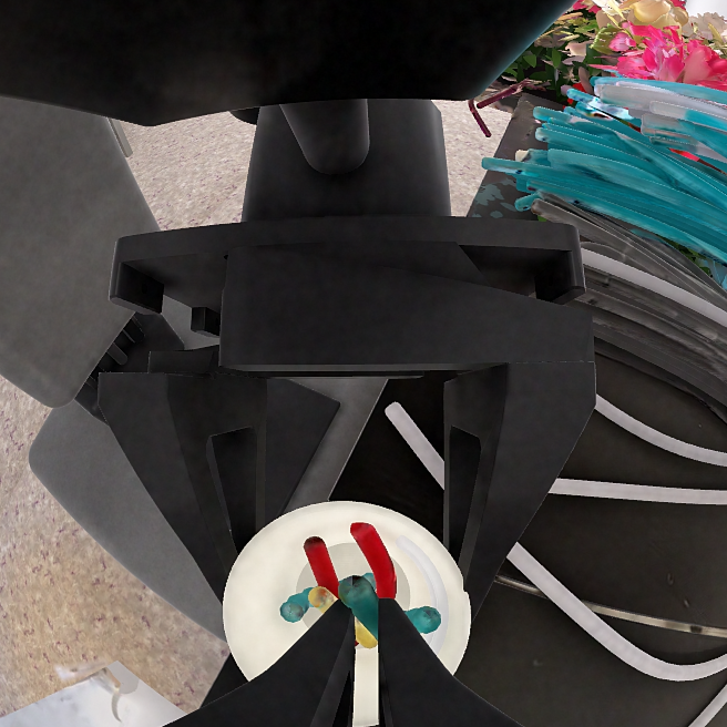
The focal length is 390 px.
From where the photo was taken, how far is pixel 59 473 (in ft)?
1.421

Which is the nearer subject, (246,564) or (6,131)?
(246,564)

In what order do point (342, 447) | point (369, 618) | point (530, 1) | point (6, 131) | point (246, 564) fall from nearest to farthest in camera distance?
point (530, 1) → point (369, 618) → point (246, 564) → point (6, 131) → point (342, 447)

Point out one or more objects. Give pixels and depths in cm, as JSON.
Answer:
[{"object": "curved white pipe cleaner", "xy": [536, 579], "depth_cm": 11.6}, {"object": "large pink artificial flower", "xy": [702, 70], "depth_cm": 10.6}]

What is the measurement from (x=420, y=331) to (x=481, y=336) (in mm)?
11

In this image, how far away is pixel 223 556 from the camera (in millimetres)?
80

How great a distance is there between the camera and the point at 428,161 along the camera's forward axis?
0.081 meters

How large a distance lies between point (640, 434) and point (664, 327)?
0.159 ft

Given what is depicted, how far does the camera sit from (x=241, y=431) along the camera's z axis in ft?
0.381

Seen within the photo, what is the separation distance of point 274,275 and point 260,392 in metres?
0.066

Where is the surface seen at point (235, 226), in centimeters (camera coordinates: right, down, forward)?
(-2.5, -2.6, 6.9)

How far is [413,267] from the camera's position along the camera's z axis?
0.068 metres

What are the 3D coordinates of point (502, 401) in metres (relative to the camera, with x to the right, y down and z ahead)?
(0.024, 0.007, 0.065)

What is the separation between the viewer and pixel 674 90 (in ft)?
0.337

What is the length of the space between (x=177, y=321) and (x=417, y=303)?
1.843ft

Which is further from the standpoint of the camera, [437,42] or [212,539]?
[212,539]

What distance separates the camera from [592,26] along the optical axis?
0.186 meters

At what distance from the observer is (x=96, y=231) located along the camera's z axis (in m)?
0.208
